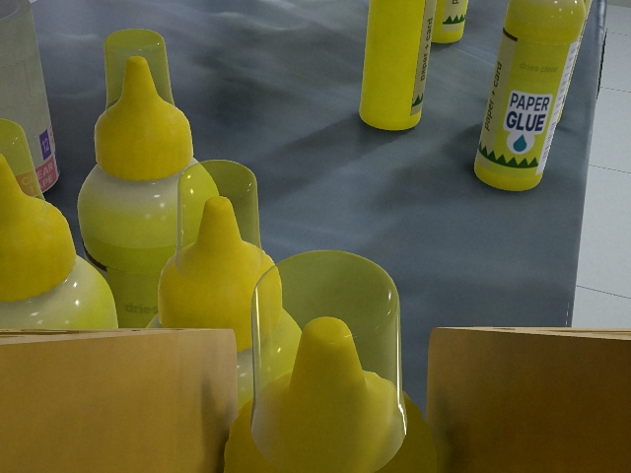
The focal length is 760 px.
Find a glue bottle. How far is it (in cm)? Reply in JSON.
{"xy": [405, 32], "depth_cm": 36.3}
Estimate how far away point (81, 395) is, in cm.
3.5
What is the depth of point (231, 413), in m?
0.08
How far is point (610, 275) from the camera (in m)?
1.77
